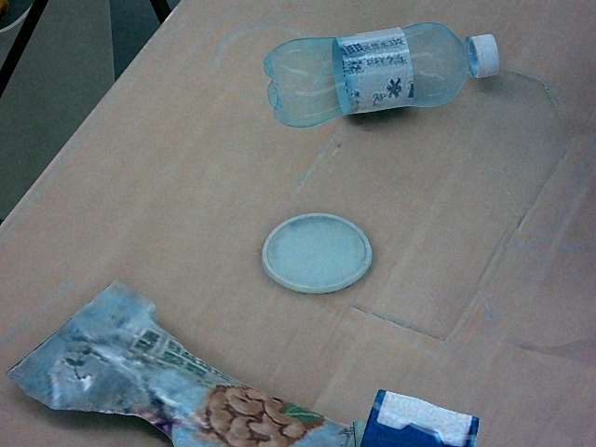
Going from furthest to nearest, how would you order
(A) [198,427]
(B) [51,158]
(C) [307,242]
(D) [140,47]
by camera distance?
(D) [140,47], (B) [51,158], (C) [307,242], (A) [198,427]

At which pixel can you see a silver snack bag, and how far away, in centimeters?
(157, 386), 106.3 centimeters

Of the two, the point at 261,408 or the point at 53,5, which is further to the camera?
the point at 53,5

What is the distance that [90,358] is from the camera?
1084 millimetres

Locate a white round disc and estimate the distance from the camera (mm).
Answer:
(305,246), 1180 mm

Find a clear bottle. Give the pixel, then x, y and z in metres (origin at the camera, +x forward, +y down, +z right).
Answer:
(385,70), at (1.224, -0.108, 0.061)

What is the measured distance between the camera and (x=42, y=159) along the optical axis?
2.109m

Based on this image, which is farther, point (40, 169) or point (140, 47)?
point (140, 47)

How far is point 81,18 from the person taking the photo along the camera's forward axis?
207.3cm

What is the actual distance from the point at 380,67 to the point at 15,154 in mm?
933

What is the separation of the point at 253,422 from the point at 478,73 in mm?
353

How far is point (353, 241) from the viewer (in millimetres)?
1182

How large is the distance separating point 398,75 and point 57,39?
890 millimetres

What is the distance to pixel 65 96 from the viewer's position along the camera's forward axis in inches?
83.09

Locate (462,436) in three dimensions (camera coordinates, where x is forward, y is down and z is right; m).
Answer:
(0.756, 0.092, 0.071)

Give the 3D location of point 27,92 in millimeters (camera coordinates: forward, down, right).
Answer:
(2013, -151, -313)

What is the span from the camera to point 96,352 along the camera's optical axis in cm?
108.6

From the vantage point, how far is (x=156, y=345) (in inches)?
42.77

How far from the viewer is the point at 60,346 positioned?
108.9 centimetres

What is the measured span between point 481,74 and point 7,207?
101.9cm
